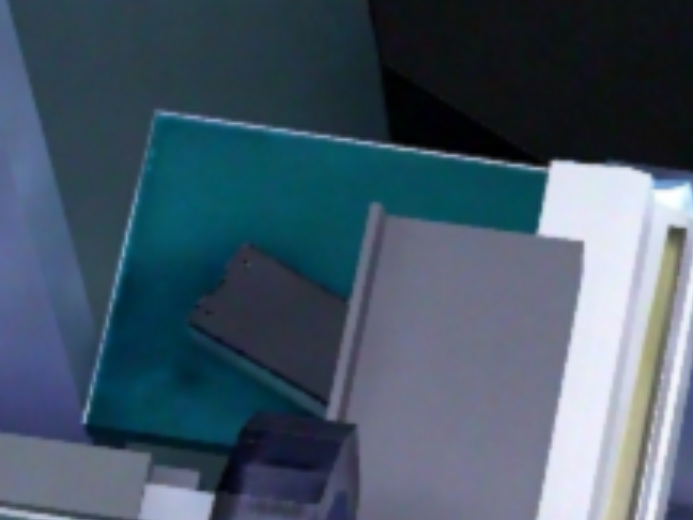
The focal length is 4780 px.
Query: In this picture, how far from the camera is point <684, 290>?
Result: 6.7 feet.
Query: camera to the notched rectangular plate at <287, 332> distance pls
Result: 7.7 feet.
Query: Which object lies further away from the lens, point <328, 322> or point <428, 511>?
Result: Point <328, 322>.
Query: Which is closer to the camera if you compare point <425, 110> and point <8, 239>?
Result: Point <8, 239>.
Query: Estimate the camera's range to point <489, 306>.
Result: 6.6 feet.
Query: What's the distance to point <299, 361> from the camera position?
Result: 7.7 feet.
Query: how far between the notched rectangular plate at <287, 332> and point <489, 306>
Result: 1.1 feet.
